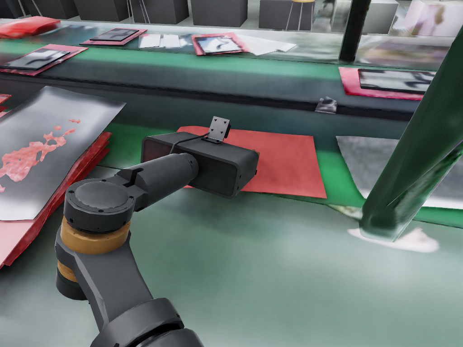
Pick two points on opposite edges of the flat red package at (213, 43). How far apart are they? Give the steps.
Real span ≈ 19.8 cm
Edge pixels: (193, 45), (242, 42)
Apparent span = √((242 − 193)² + (45 − 42)²) = 49 px
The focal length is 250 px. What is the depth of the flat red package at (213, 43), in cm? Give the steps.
Distance = focal length × real span ÷ apparent span = 250 × 19.8 ÷ 49 = 101.0 cm
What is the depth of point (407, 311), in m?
0.285
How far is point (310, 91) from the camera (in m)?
0.710
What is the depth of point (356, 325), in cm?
27.5
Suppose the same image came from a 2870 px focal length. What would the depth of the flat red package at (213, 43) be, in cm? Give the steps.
Distance = focal length × real span ÷ apparent span = 2870 × 19.8 ÷ 49 = 1159.7 cm
